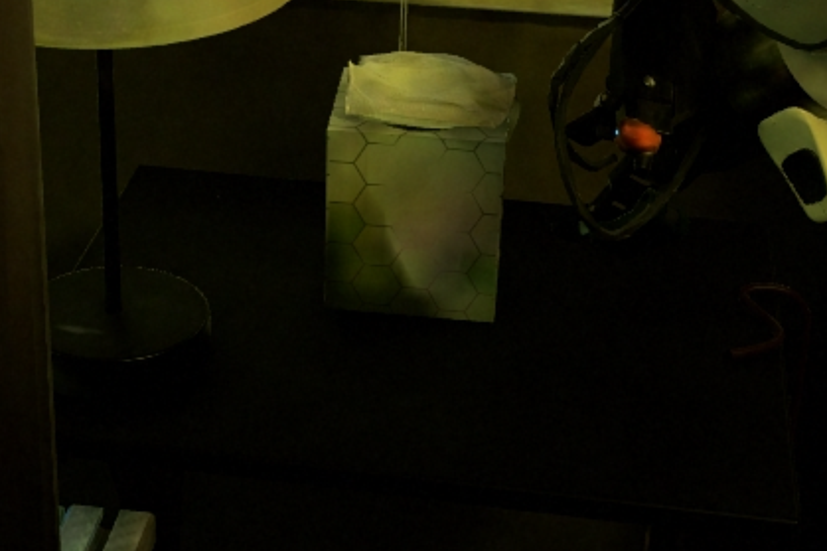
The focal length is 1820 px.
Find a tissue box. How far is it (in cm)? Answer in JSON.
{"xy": [387, 176], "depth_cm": 113.3}
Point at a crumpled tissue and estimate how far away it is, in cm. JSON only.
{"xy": [391, 89], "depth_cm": 114.1}
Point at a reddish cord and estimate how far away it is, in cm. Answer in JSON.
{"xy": [745, 352], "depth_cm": 113.3}
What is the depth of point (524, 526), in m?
1.605
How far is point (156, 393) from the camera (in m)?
1.086
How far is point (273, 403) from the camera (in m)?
1.082
